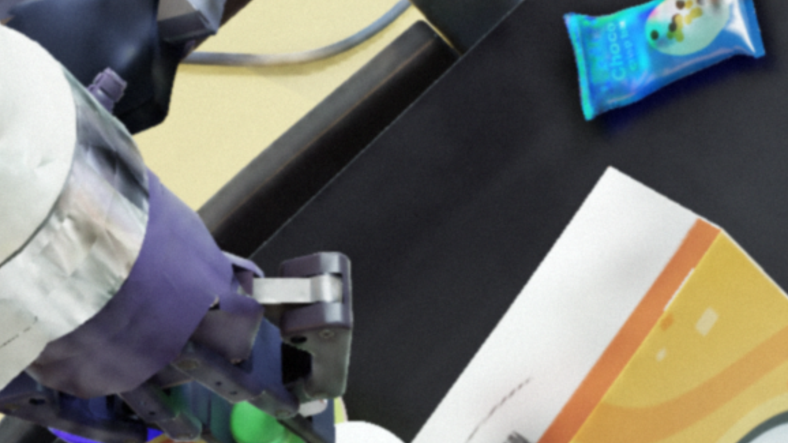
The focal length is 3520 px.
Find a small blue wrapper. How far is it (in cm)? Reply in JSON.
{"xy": [721, 8], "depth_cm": 148.1}
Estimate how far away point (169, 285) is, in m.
1.107
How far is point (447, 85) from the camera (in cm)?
154.7
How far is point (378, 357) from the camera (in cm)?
151.3
